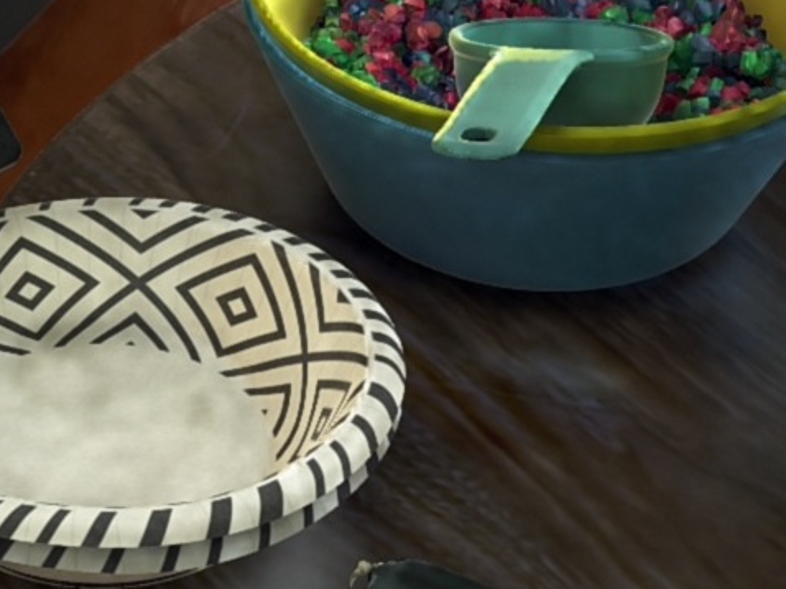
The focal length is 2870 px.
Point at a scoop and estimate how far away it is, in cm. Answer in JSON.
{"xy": [517, 73], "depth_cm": 75.5}
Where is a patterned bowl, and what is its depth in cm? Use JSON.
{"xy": [41, 366], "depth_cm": 77.0}
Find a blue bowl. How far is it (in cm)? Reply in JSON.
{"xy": [569, 206], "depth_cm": 76.3}
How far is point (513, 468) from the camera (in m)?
0.749
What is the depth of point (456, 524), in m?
0.730
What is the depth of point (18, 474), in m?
0.734
